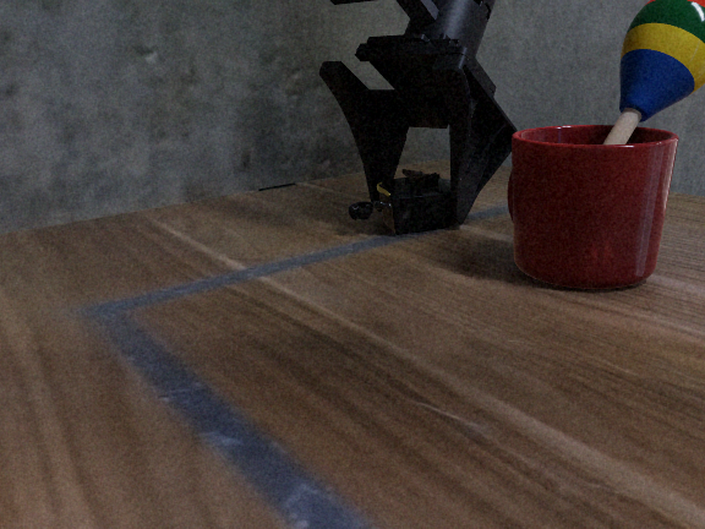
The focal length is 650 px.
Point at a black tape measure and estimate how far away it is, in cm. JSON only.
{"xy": [432, 195], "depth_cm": 46.9}
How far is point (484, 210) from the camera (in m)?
0.54
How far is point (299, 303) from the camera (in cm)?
35.7
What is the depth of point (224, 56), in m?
0.61
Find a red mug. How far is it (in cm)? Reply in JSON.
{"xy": [573, 227], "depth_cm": 34.5}
